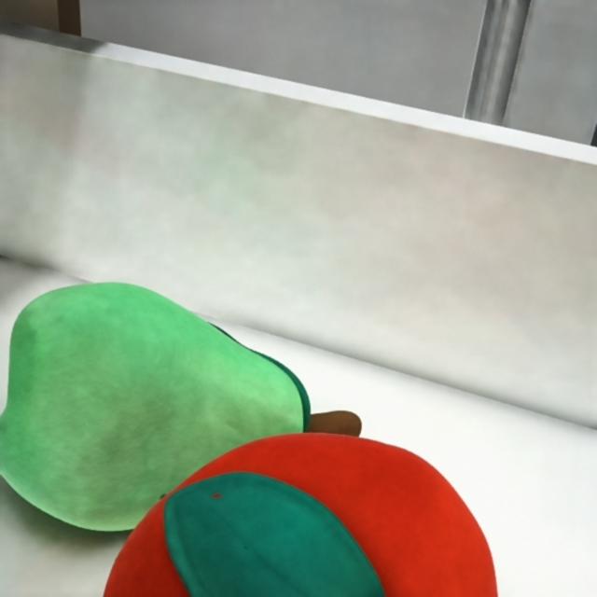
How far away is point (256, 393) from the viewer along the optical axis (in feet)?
0.73

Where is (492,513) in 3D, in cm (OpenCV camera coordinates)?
(5.8, 6.4, 25.0)

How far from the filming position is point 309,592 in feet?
0.46

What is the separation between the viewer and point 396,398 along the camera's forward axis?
289mm

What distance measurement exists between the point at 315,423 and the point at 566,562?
8.2 cm

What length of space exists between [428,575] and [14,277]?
0.756ft

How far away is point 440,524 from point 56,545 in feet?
0.40

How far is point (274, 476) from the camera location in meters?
0.15

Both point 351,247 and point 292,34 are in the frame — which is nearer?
point 351,247

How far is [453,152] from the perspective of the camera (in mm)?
251

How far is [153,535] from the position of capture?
154 mm

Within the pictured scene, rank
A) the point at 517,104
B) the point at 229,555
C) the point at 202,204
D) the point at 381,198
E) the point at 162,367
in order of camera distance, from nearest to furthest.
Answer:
the point at 229,555
the point at 162,367
the point at 381,198
the point at 202,204
the point at 517,104

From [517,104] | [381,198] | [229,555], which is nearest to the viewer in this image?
[229,555]

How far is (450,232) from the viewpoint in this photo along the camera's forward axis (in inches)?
10.43

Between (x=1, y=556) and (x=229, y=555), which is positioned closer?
(x=229, y=555)

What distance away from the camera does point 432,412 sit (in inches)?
11.20

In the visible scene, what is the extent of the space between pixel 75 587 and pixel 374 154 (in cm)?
15.1

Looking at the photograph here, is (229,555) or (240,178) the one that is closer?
(229,555)

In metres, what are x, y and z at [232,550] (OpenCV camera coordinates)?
(-0.011, 0.043, 0.142)

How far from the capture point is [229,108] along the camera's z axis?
268mm

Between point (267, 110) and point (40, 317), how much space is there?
0.10 meters

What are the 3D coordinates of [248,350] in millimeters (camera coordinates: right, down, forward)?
(-14, 14, 233)

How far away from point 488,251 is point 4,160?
180 millimetres
